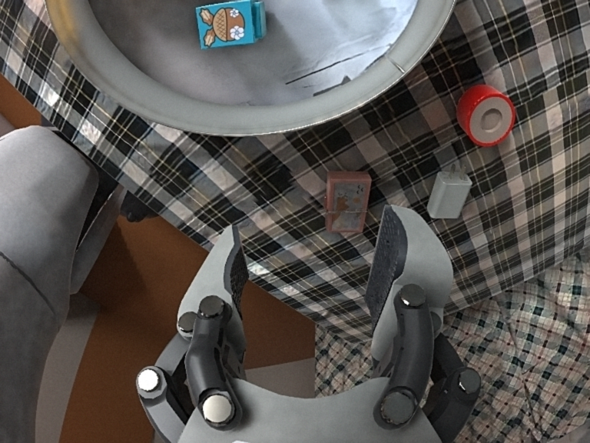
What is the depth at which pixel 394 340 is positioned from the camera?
73 millimetres

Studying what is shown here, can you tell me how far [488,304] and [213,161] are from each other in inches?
28.62

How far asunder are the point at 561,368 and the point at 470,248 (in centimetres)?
45.4

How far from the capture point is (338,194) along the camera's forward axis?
28.4cm

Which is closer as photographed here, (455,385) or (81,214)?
(455,385)

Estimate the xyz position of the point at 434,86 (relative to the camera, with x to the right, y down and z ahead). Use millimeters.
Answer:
(119, -115, 212)

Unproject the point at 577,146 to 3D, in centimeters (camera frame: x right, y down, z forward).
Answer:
(34.0, -9.0, 22.6)

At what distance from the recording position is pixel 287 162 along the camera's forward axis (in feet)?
0.906

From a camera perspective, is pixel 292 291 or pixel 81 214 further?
pixel 292 291

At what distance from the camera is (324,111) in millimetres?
186

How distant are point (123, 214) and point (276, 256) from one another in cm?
80.0

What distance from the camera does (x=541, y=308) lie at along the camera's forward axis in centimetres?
50.8

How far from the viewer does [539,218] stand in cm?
31.1

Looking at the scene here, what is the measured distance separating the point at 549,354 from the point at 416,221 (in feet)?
2.320

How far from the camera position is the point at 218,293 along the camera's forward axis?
0.320 feet

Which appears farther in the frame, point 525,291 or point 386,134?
point 525,291

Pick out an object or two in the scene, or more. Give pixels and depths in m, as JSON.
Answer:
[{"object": "red cylinder", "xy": [487, 109], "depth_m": 0.196}, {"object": "turquoise box", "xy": [215, 27], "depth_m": 0.157}, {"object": "white usb charger", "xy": [452, 192], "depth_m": 0.265}, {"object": "pink case", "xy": [341, 184], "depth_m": 0.275}]

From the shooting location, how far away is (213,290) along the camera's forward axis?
9.8 centimetres
